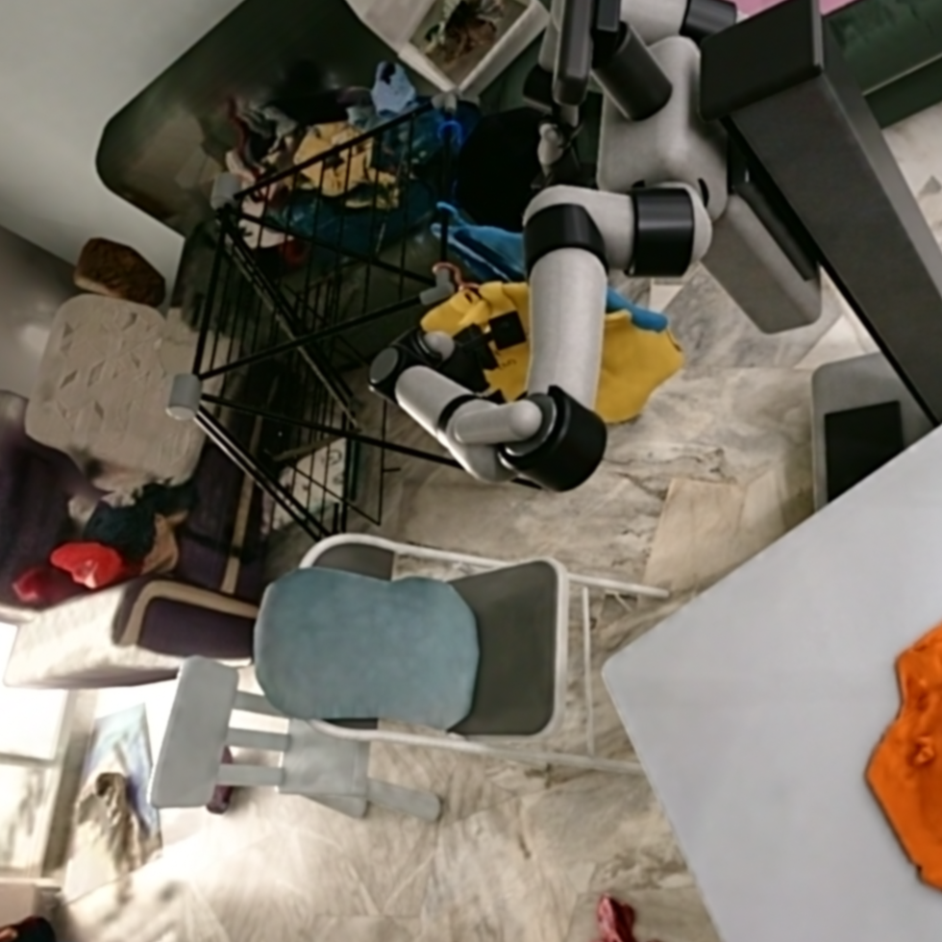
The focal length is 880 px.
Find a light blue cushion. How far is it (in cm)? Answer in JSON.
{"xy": [362, 645], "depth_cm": 171.5}
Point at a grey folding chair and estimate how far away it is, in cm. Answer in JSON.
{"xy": [516, 712], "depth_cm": 174.2}
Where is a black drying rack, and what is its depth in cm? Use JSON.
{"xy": [226, 199], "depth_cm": 226.5}
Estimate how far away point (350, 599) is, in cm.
174.2
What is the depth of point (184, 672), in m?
2.151
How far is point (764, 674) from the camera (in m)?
1.144
